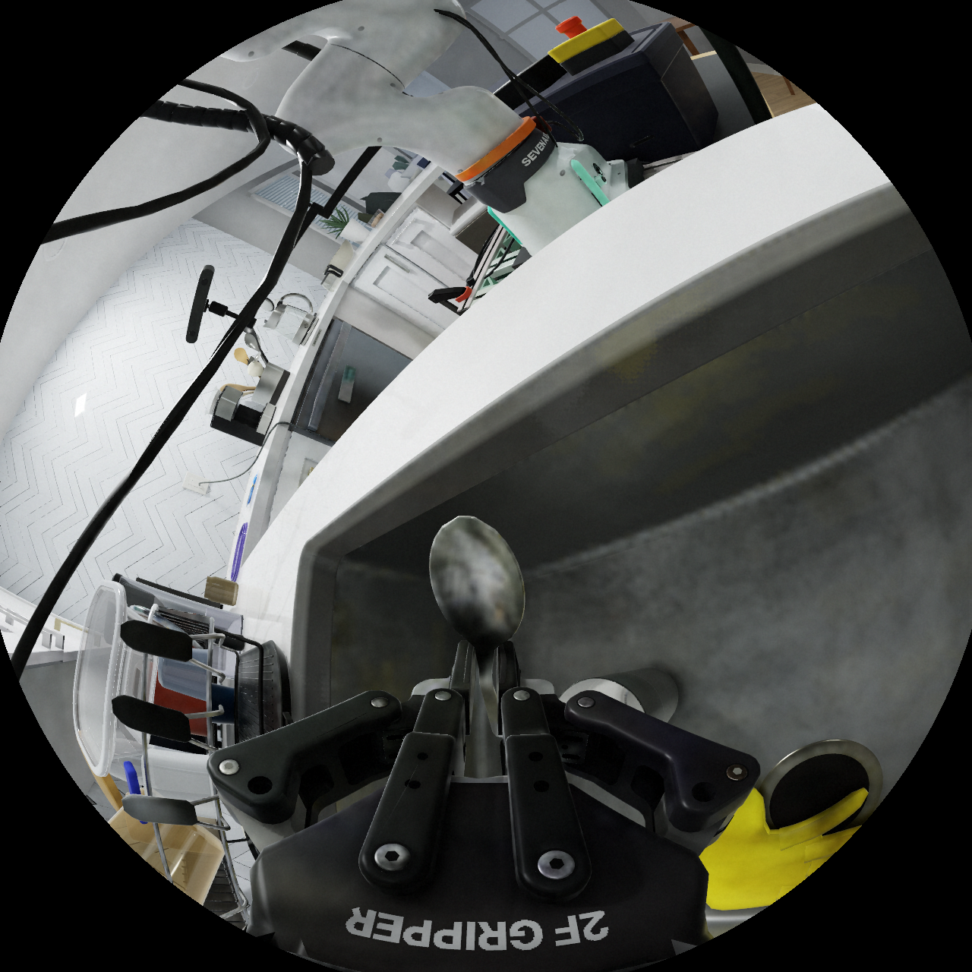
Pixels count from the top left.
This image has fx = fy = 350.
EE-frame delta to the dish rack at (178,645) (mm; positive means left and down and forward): 213, 40, 23
